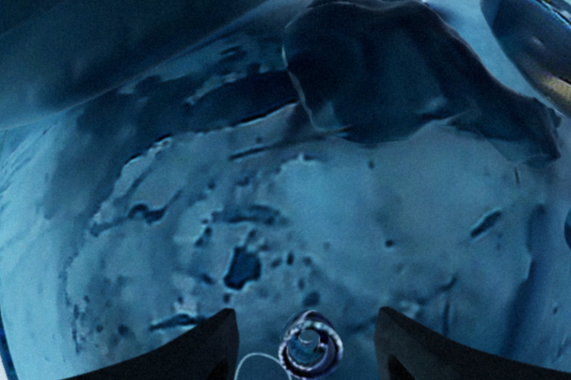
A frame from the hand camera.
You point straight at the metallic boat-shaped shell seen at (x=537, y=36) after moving 162 mm to the right and 132 mm up.
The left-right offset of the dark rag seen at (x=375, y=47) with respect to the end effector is 35 mm to the right.
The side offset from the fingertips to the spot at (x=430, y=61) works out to 64 mm to the right.
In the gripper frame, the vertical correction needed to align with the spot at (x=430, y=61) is 94 mm up.
